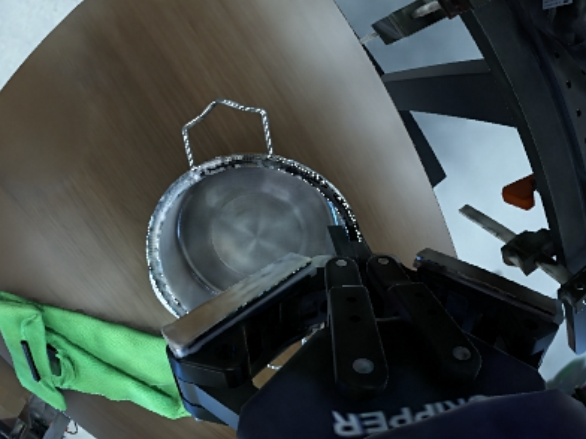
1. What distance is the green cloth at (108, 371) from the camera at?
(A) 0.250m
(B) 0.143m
A
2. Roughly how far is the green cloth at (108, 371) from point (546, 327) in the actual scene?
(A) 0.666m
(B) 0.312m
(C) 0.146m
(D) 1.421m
B
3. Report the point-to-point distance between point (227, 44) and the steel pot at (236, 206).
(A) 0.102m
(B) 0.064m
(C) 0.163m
A
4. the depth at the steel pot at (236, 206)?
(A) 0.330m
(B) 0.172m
B
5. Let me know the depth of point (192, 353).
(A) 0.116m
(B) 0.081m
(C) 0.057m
B
